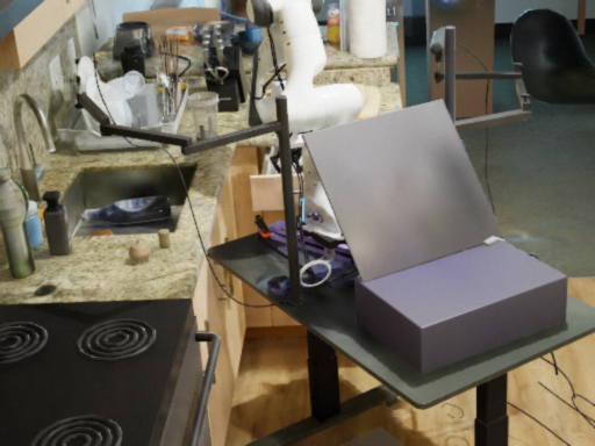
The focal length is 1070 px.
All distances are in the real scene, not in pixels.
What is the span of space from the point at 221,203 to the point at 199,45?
103.4 cm

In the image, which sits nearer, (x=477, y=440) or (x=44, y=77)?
(x=477, y=440)

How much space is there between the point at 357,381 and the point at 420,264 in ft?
3.889

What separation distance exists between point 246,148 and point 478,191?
1.078m

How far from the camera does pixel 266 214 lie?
3.715 metres

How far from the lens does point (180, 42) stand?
14.070 ft

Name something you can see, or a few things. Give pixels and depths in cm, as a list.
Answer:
- paper towel roll (360, 42): 389.0 cm
- white cup (134, 76): 355.5 cm
- tap spout (33, 180): 314.9 cm
- dark blue bottle (159, 206): 335.7 cm
- green bottle (8, 211): 263.2 cm
- small dark bottle (52, 220): 279.4 cm

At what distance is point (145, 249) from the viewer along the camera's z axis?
108.82 inches

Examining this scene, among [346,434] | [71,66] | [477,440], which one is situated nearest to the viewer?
[477,440]

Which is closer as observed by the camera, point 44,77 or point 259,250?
point 259,250

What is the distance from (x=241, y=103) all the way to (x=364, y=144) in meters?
1.269

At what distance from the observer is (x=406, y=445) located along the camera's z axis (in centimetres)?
338.2

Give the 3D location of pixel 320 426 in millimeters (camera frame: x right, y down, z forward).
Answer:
(72, 647, 3383)

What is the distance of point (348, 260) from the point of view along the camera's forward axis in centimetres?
291.9

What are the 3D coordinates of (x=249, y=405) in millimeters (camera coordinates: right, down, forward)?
(-164, 624, 3637)

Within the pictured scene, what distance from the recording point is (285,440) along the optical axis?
10.914 ft

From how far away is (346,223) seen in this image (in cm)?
260.9

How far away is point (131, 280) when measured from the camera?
2.688m
